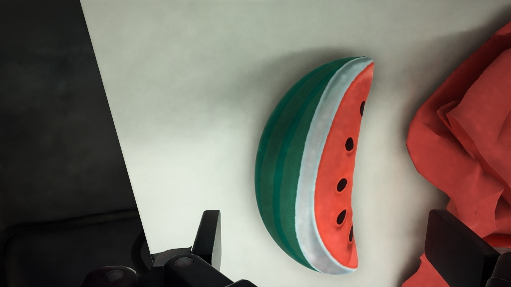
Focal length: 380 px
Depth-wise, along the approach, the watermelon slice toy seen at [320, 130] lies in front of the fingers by 3 cm.
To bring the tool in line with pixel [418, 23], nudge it right.
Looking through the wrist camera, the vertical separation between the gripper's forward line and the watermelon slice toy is 3 cm up.
